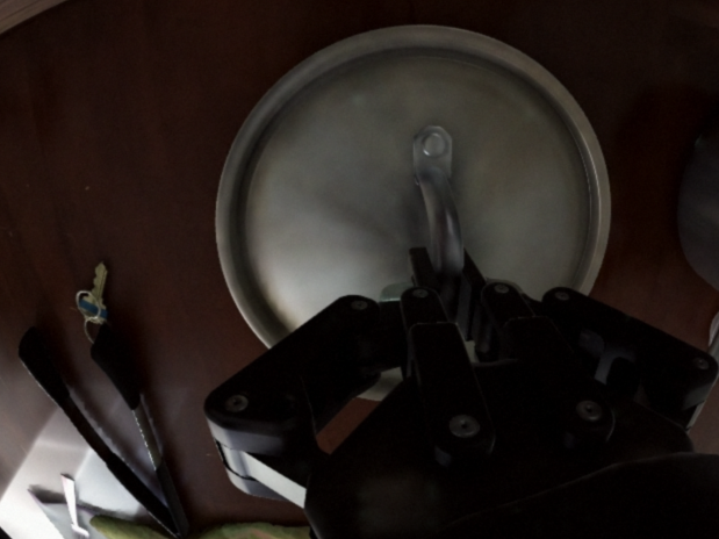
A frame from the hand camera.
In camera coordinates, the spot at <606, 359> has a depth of 4 inches.
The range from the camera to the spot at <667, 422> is 3 inches.
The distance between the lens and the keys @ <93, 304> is 10 inches.
